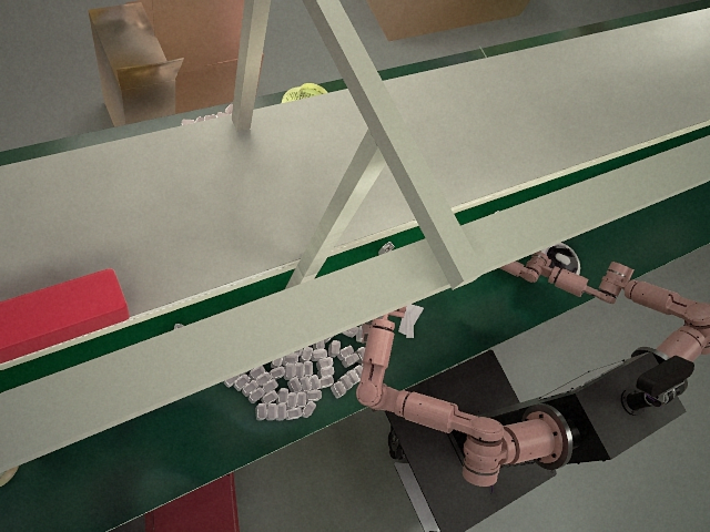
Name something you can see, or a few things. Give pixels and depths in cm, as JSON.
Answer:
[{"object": "grey post", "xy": [342, 202], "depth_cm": 114.1}, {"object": "white cloth", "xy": [408, 316], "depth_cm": 202.4}]

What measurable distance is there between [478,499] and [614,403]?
96.6 cm

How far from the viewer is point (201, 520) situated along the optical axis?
190.5 cm

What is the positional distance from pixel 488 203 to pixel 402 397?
3.497ft

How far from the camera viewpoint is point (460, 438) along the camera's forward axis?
229.4cm

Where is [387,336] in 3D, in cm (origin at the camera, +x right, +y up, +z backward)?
(8.5, -18.3, -153.0)

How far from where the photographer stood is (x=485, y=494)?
2.304m

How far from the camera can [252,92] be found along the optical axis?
1461 mm

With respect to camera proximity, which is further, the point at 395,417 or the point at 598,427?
the point at 395,417

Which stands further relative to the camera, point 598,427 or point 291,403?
point 291,403

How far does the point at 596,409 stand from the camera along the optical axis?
1499mm

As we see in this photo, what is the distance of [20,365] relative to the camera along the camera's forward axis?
1.651 metres

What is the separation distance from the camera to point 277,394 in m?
1.793

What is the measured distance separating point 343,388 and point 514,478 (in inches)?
38.46

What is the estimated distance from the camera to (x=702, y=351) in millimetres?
1773

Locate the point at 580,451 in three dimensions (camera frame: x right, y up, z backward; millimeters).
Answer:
(595, -490, -1554)

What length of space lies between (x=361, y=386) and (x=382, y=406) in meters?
0.083

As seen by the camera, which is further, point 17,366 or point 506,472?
point 506,472
